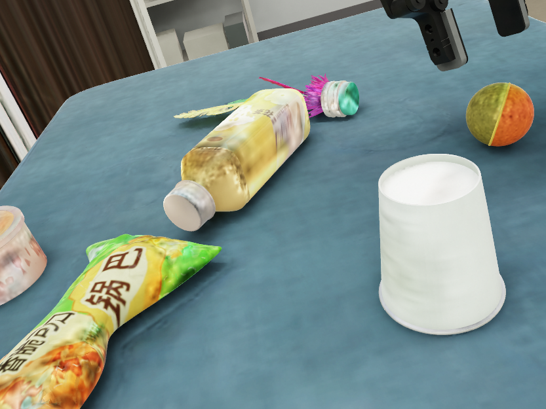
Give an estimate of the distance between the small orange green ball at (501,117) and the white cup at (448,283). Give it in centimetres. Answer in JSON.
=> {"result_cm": 19.6}
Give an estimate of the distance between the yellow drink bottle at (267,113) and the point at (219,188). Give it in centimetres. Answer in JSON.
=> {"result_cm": 9.7}
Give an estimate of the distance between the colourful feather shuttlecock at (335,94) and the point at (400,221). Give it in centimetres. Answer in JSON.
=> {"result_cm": 31.1}
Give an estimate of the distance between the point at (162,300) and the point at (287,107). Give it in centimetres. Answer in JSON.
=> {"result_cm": 22.3}
